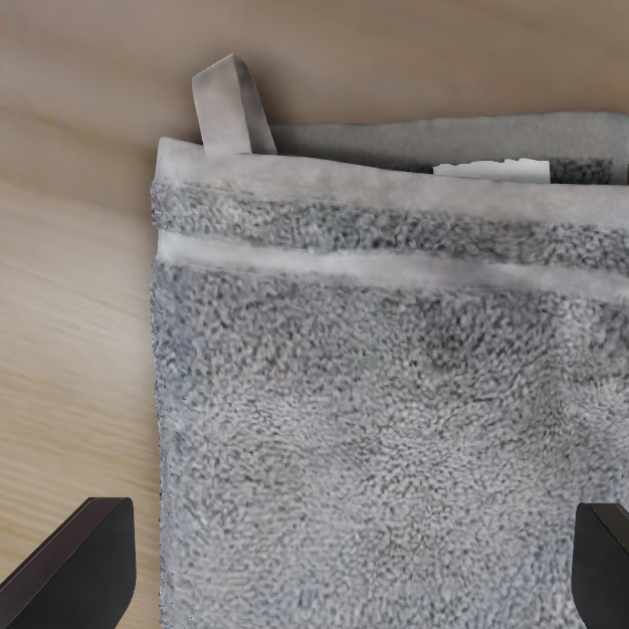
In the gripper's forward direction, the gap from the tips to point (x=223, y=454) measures 50 millimeters.
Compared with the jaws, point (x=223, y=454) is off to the left.
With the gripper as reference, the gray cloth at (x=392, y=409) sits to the right.
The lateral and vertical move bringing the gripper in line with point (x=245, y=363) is 37 millimeters to the left and 18 millimeters up.
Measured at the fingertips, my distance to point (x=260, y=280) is 74 millimeters.
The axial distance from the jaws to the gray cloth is 46 millimeters.
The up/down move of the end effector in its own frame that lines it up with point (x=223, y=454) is 14 millimeters down.
